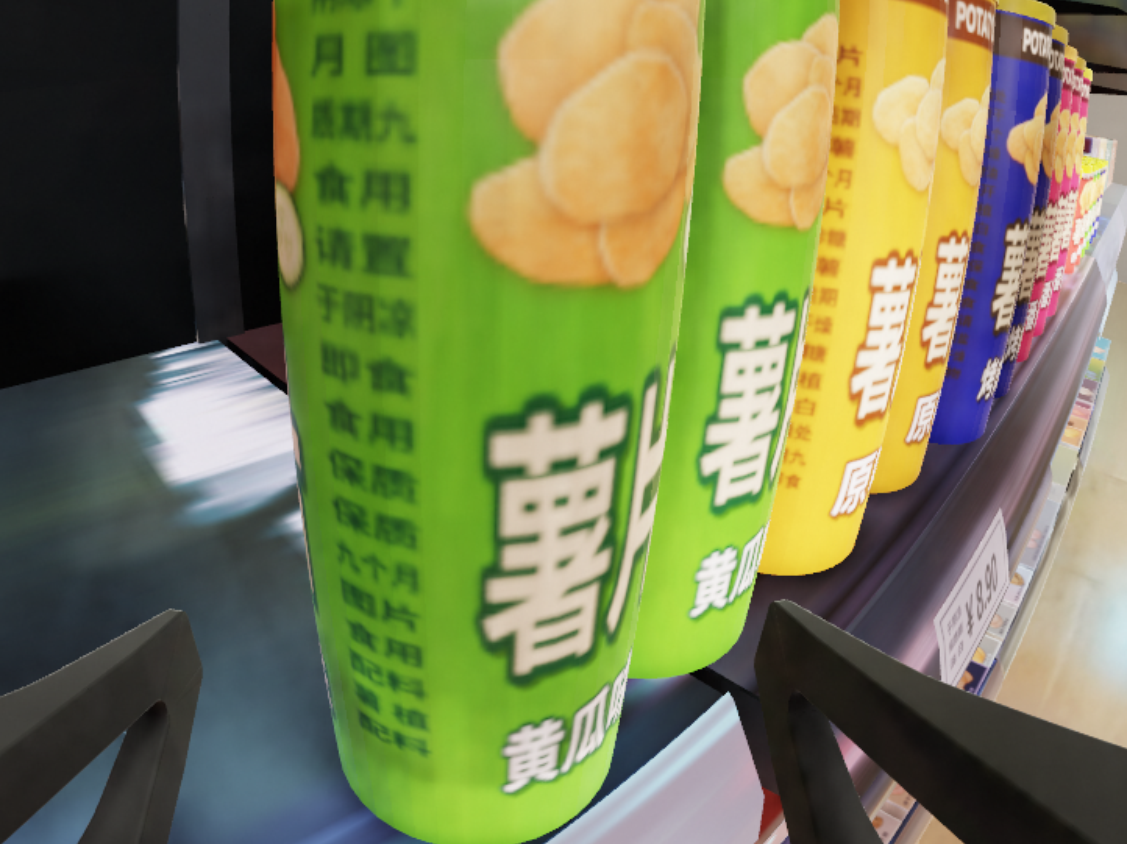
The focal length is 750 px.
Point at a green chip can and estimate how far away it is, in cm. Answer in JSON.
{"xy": [528, 276], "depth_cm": 9.4}
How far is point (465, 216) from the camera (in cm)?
9.1
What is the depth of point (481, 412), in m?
0.100
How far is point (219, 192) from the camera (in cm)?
40.2
